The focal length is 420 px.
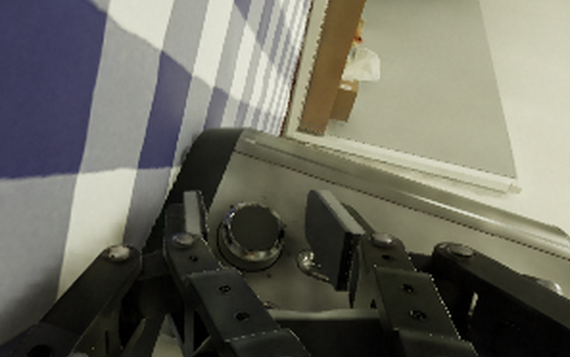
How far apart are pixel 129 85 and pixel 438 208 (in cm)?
14.2

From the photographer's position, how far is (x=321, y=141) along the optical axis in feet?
4.17

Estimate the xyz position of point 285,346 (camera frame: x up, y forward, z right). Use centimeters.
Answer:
(-2.9, 7.5, -0.1)

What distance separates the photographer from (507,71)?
1.82m

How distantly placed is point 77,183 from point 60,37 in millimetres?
41

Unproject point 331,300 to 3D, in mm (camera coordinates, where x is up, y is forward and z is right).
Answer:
(-47, 170, 14)

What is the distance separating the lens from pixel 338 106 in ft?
4.11

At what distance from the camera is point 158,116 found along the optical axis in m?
0.15

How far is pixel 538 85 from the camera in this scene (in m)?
1.77

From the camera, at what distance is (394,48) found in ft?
5.76

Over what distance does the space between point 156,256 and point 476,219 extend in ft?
0.47

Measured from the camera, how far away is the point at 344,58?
1097 millimetres

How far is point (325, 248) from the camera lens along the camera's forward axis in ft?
0.50

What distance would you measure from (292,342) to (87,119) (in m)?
0.07

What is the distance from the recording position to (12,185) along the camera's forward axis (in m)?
0.08

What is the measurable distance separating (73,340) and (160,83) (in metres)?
0.10

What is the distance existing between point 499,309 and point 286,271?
0.07 m

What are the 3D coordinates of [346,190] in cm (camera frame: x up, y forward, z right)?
(-0.6, 19.7, 2.2)
